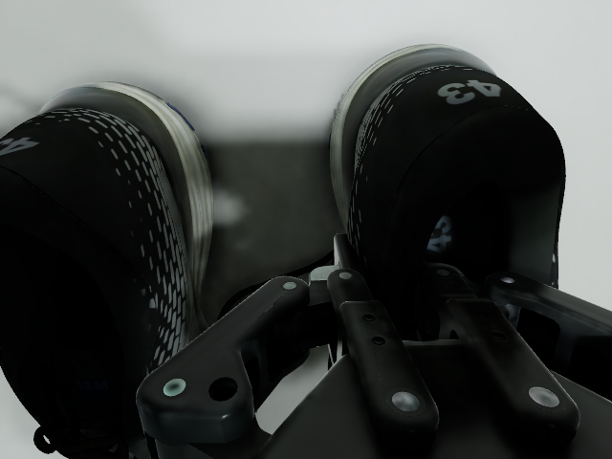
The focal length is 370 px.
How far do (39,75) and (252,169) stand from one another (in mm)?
117

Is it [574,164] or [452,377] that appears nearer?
[452,377]

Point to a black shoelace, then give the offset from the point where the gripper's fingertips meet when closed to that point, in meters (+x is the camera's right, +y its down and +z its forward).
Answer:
(96, 424), offset (-0.116, 0.070, -0.013)

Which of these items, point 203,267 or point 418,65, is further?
point 203,267

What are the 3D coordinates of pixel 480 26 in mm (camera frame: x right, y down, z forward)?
(84, -98, 180)

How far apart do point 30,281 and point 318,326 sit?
12.0 centimetres

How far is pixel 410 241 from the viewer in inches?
4.55

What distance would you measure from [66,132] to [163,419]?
0.361 feet

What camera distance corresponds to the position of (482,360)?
8.1cm

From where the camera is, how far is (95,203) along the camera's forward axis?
12.6cm

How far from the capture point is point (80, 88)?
0.172 m

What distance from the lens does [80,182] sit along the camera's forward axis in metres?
0.123

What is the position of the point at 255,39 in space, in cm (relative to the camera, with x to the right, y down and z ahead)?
(-2.5, -9.3, 18.3)

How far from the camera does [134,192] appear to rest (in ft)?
0.470

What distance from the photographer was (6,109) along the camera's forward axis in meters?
0.198

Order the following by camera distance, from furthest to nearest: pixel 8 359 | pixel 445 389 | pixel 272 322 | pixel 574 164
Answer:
pixel 574 164, pixel 8 359, pixel 272 322, pixel 445 389

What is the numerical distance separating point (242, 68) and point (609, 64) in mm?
182

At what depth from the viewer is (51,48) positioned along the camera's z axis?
7.34 inches
